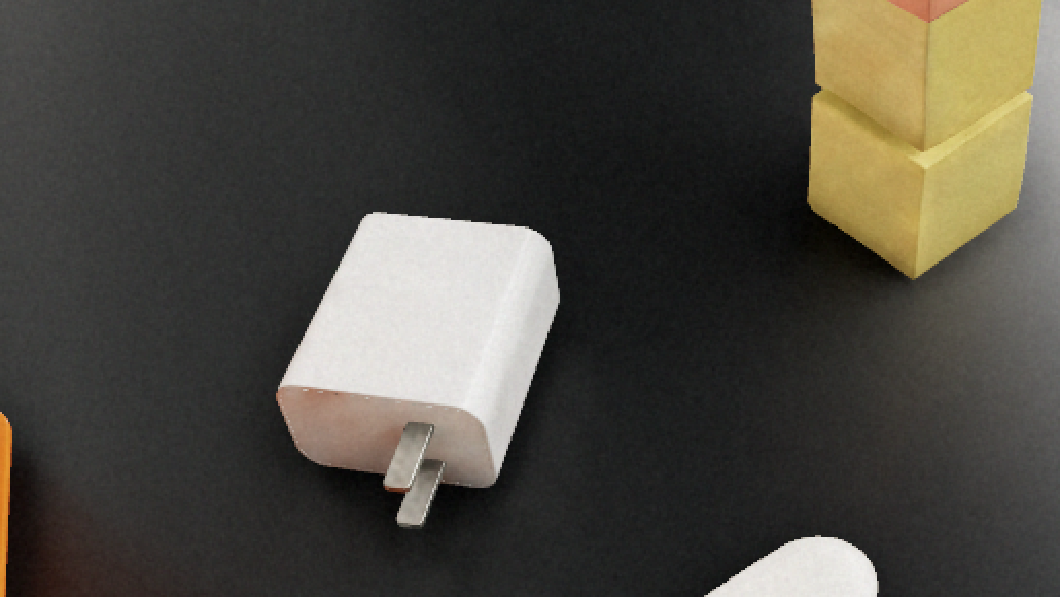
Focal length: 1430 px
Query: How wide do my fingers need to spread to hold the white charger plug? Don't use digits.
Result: five centimetres
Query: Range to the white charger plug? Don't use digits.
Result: twenty-nine centimetres
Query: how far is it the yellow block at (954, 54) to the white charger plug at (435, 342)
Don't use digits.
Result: twelve centimetres
